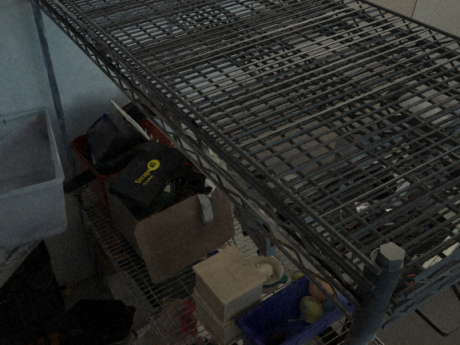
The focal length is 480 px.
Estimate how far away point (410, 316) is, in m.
2.23
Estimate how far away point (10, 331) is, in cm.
175.0
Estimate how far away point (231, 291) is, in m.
1.28
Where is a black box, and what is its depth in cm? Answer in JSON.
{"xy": [139, 178], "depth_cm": 158.1}
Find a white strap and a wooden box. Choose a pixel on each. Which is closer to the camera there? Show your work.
White strap: at (205, 204), depth ≈ 157.6 cm
Wooden box: at (231, 278), depth ≈ 131.0 cm
Depths: 131.0 < 157.6
Answer: wooden box
